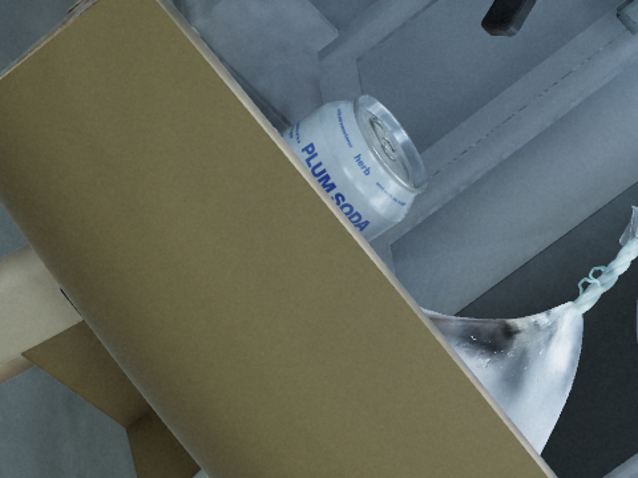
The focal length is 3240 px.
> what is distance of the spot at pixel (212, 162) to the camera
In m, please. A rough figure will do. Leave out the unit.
1.4
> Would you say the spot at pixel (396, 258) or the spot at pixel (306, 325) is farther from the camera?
spot at pixel (396, 258)
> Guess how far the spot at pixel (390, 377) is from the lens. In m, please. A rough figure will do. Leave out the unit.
1.4
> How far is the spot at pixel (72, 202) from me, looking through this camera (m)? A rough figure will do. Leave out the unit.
1.4
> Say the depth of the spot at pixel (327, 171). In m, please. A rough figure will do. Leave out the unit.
1.5
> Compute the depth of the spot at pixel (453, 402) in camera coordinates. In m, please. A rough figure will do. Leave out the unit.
1.4
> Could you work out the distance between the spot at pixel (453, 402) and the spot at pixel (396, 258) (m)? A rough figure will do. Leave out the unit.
2.0
